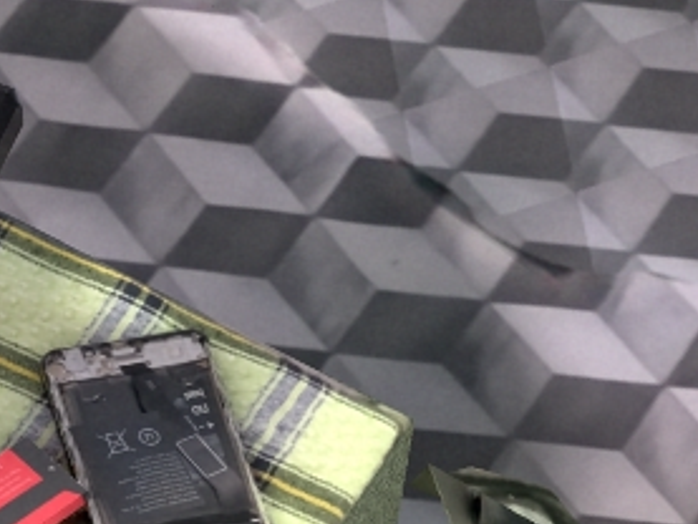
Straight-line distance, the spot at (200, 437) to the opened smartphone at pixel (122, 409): 0.04 m.
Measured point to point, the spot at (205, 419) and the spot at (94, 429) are 0.05 m apart.
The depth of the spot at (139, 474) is 2.17 m.
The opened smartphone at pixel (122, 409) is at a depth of 2.20 m.
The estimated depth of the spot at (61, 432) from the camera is 2.19 m.
